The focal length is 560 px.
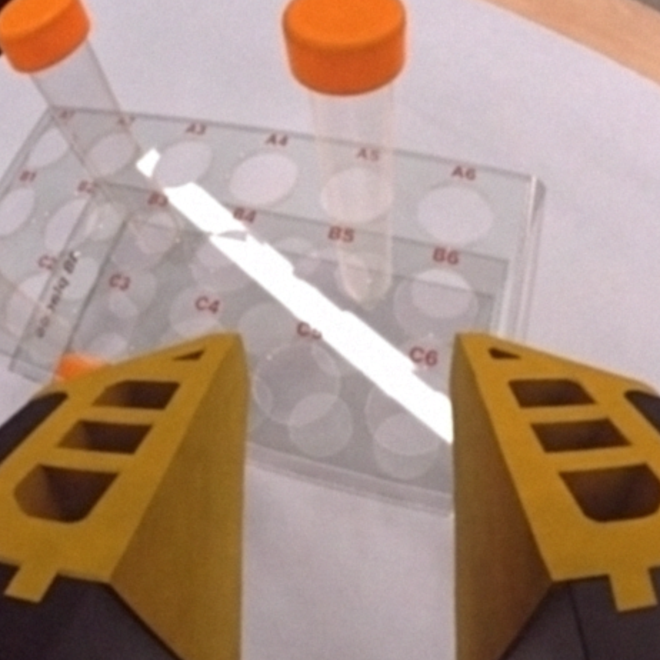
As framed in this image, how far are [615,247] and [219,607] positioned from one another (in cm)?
18.9

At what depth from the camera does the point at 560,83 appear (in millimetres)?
226

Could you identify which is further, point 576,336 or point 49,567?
point 576,336

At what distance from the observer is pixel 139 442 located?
68 mm

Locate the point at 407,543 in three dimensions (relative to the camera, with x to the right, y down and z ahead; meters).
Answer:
(0.024, 0.068, 0.166)

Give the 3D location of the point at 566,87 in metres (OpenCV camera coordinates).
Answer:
(0.109, -0.111, 0.225)

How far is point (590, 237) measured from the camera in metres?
0.197

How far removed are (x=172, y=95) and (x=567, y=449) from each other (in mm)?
248

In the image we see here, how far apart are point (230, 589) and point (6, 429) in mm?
42

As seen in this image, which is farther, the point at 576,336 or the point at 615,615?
the point at 576,336

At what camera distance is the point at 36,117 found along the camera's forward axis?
256 mm

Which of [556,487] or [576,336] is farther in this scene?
[576,336]

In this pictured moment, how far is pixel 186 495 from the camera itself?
62 mm

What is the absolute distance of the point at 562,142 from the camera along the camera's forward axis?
214 mm

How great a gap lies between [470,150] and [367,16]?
0.150 metres

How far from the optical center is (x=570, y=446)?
0.067 meters

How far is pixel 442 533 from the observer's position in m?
0.166

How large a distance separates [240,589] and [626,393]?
0.224 ft

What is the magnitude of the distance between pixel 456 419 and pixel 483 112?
17.6cm

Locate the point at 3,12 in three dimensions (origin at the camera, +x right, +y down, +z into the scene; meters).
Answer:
(-0.074, -0.068, 0.094)

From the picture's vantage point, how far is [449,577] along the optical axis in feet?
0.526
